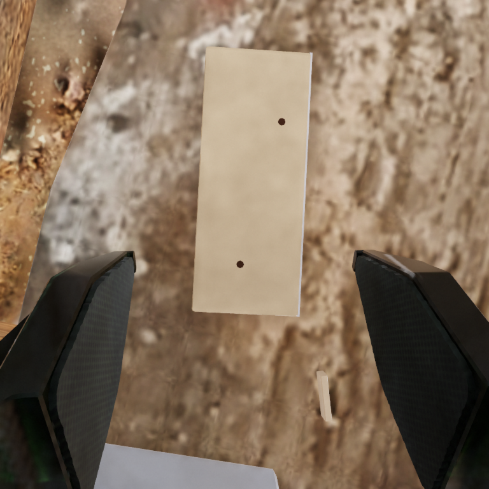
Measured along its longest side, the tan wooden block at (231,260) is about 6.9 cm.
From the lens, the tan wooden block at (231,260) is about 11.3 cm away.
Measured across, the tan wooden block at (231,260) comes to 2.8 cm.
